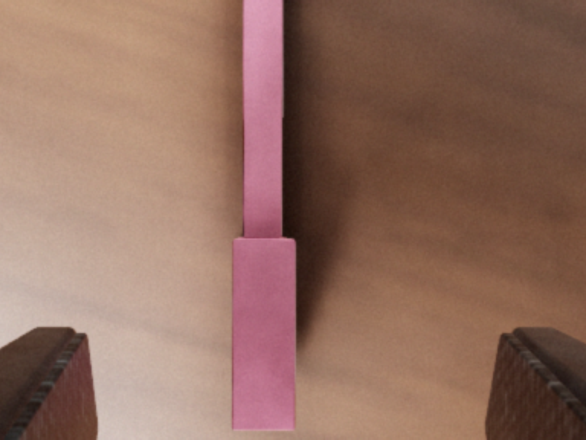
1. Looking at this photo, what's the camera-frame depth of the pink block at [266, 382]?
About 11 cm.
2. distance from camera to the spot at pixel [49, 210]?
About 14 cm.
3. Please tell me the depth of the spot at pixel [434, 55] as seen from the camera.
About 14 cm.
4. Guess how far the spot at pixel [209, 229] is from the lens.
About 14 cm.
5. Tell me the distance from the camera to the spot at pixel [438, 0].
About 14 cm.
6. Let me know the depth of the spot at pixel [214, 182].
About 14 cm.
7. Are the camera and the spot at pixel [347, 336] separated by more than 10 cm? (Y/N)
Y.
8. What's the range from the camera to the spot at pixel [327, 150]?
About 14 cm.
